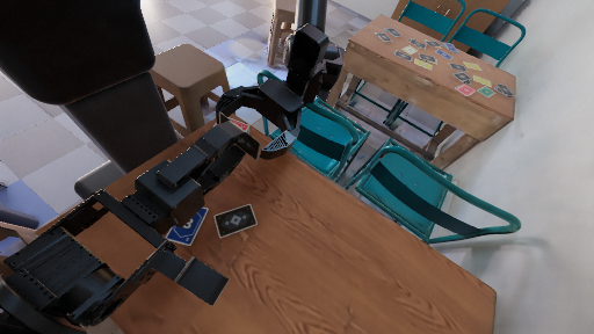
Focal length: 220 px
the card at (246, 220) distance from lens (inches) ... 18.9
estimated 3D distance, the teal chair at (410, 195) to the card at (246, 220) (inches) ... 19.1
Distance (pixel (132, 96), pixel (362, 237)) (inches) ... 24.6
proximity winner pixel (205, 159) vs the teal chair at (410, 195) ... pixel (205, 159)
